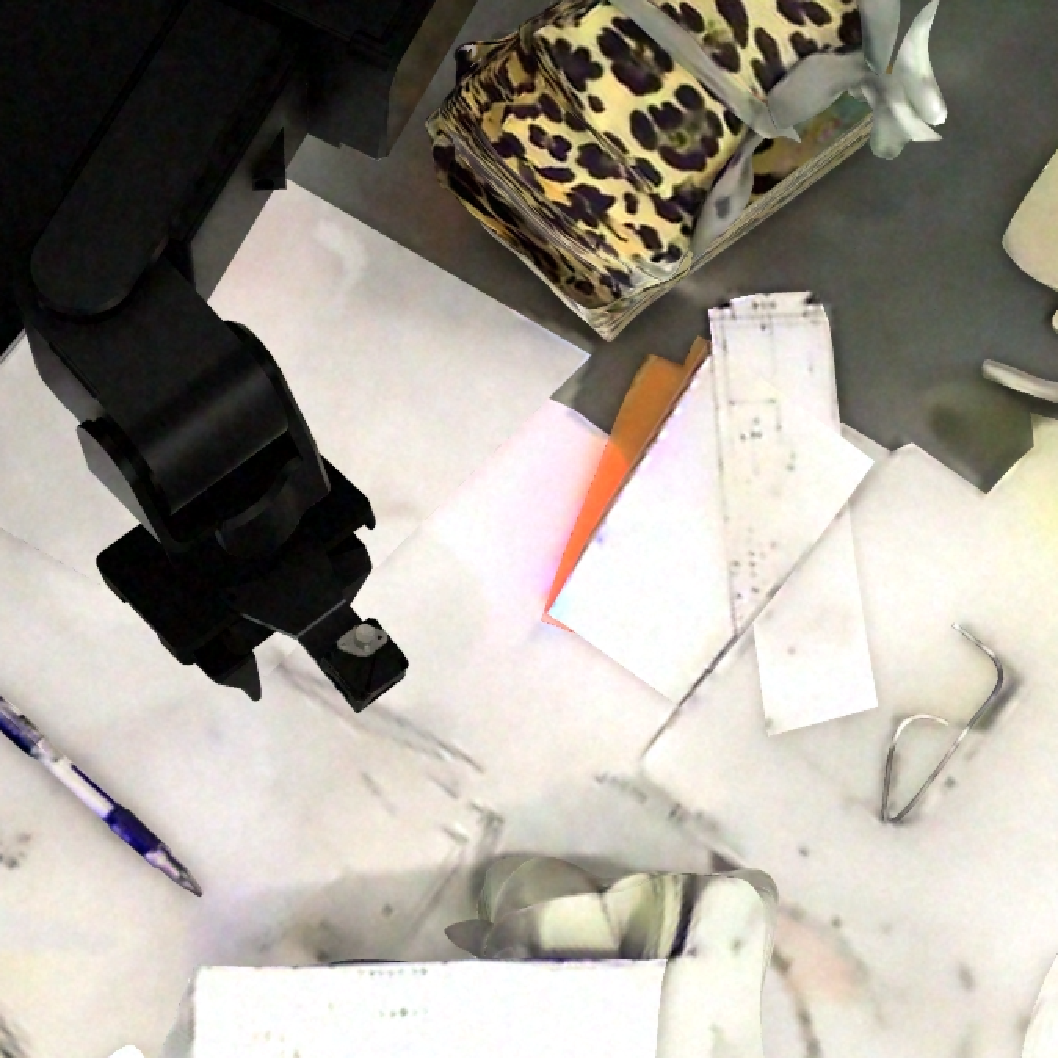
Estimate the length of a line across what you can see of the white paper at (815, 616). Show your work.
Actual size ≈ 5.7 cm
Edges: (752, 626), (861, 610)
Apparent size = √((861 - 752)² + (626 - 610)²) = 110 px
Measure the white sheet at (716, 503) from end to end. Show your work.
Actual size ≈ 16.4 cm
Edges: (608, 656), (791, 400)
Apparent size = √((791 - 608)² + (656 - 400)²) = 315 px
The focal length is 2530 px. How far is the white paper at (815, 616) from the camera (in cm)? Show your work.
Distance from the camera = focal length × actual size / apparent size = 2530 × 5.7 / 110 = 131.1 cm
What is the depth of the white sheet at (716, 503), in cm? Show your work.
Distance from the camera = focal length × actual size / apparent size = 2530 × 16.4 / 315 = 131.7 cm
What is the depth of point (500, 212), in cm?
121.0
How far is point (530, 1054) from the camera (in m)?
1.105
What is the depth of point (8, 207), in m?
1.788
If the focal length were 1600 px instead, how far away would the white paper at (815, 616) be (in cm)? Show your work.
Distance from the camera = focal length × actual size / apparent size = 1600 × 5.7 / 110 = 82.9 cm
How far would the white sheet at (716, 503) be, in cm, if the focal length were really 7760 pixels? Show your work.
Distance from the camera = focal length × actual size / apparent size = 7760 × 16.4 / 315 = 404.0 cm
